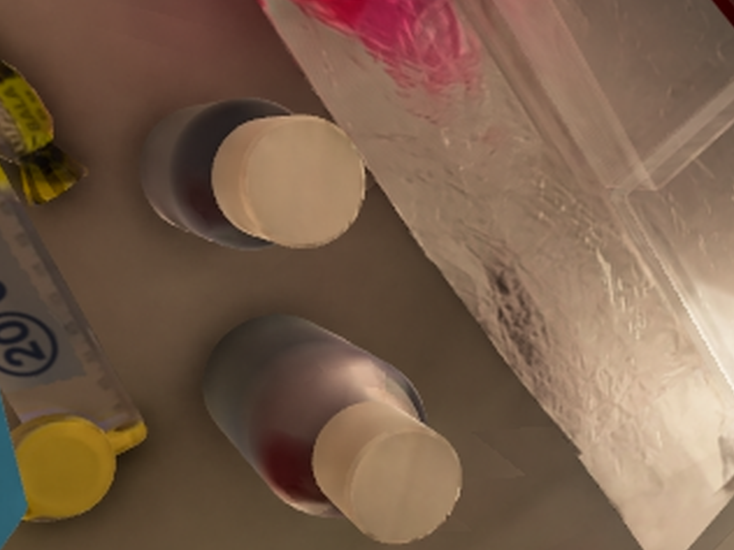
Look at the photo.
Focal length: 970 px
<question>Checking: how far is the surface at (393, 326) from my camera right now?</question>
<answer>Roughly 31.4 centimetres from the viewpoint.</answer>
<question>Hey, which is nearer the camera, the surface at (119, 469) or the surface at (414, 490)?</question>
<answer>The surface at (414, 490).</answer>
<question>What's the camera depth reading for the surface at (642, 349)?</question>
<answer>Around 34.9 centimetres.</answer>
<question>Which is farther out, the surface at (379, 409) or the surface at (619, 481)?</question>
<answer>The surface at (619, 481) is further away.</answer>
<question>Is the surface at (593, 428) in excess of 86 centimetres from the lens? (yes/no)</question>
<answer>no</answer>
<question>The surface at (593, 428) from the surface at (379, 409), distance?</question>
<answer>The distance is about 15.3 centimetres.</answer>
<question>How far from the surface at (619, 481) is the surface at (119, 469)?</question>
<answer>roughly 17.9 centimetres</answer>
